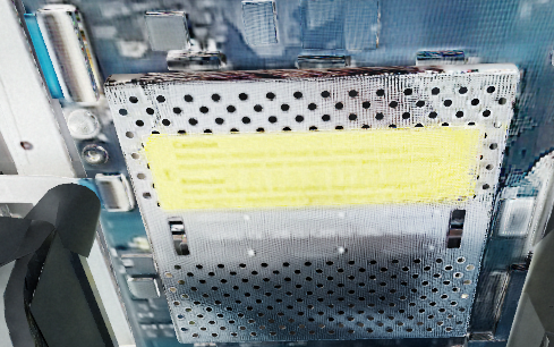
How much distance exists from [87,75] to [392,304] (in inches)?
3.62

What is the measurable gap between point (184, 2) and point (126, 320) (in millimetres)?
98

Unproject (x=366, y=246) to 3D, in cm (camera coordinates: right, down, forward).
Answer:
(2.1, 1.7, 13.5)

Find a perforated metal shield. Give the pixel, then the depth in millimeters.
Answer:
[343, 205], 128 millimeters

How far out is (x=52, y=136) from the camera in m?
0.133

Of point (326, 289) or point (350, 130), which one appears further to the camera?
point (326, 289)

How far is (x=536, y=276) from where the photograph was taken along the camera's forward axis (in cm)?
10.8

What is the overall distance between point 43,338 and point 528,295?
83mm

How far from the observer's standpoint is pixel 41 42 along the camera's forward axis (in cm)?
11.5

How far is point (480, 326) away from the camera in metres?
0.160

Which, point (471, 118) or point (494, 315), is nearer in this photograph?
point (471, 118)

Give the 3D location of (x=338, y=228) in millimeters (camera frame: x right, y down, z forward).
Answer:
(14, 12, 132)

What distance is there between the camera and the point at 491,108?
0.112 m

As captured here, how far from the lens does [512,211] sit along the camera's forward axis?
134mm

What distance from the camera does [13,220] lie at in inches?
3.79

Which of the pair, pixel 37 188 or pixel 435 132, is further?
pixel 37 188

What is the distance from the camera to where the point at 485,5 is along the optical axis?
10.6 centimetres

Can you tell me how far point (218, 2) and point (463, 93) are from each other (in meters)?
0.050
